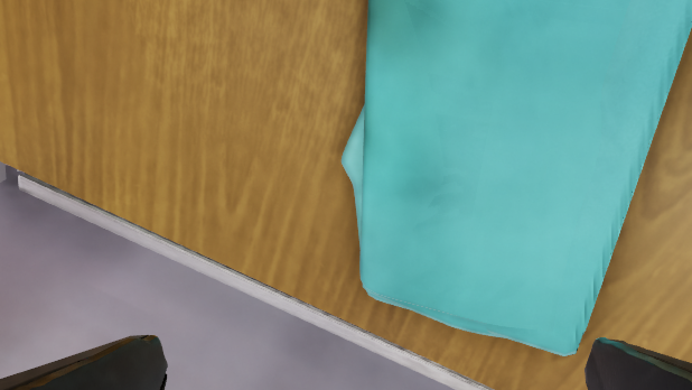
* **shallower of pixel (272, 33) and pixel (149, 186):** pixel (272, 33)
* **est. distance pixel (440, 362) to pixel (272, 33):** 16.8 cm
* **pixel (311, 94) / pixel (505, 110) distance:** 7.9 cm
* **pixel (440, 362) z distance from camera:** 29.5 cm
* **excess range of pixel (374, 330) relative to pixel (505, 110):** 9.3 cm
